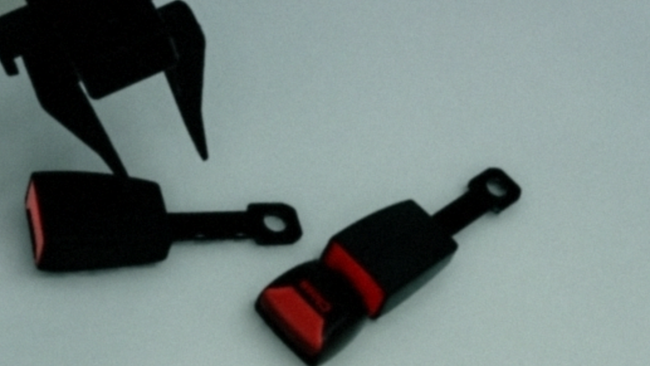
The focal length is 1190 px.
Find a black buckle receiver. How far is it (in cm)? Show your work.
Location: (392, 269)
Edges: (402, 201), (450, 261)
Size in pixels = √((450 - 402)² + (261 - 201)²) = 77 px
Real size ≈ 4.6 cm
Distance from the camera = focal length · real size / size in pixels = 1190 · 4.6 / 77 = 71.1 cm
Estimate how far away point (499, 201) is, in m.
0.759
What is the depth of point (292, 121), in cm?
75.9
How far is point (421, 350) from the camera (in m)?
0.690
